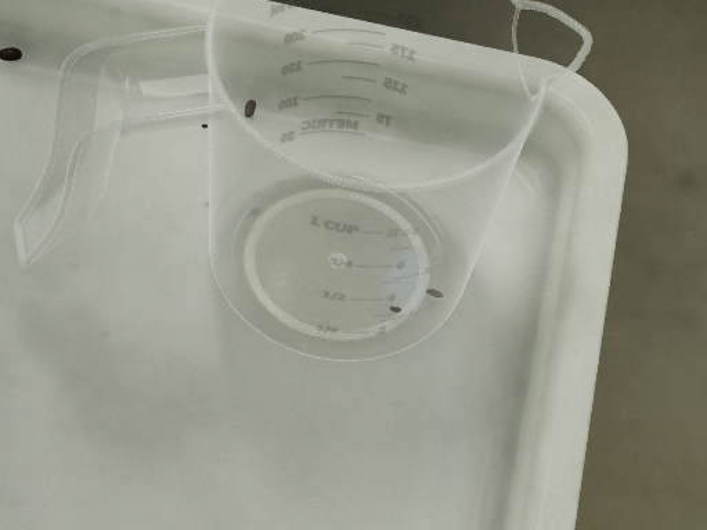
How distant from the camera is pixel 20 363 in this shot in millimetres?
545

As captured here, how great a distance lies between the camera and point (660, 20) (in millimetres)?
1674

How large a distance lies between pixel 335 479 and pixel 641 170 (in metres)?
1.07

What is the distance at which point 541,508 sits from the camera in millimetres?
512

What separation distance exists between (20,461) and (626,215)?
3.495 ft

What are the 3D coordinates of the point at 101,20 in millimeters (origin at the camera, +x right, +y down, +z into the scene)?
(-70, -68, 596)

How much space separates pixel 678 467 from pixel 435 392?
90.0 cm

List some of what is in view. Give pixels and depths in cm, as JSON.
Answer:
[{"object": "clear measuring cup", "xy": [363, 256], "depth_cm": 50.8}]

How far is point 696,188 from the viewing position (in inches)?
62.02

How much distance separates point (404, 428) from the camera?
54.8 centimetres

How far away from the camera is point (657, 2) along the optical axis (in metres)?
1.69

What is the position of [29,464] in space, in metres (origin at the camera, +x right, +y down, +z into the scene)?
(-0.080, 0.049, 0.528)

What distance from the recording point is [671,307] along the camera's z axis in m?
1.51

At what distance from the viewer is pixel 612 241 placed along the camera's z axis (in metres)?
0.56
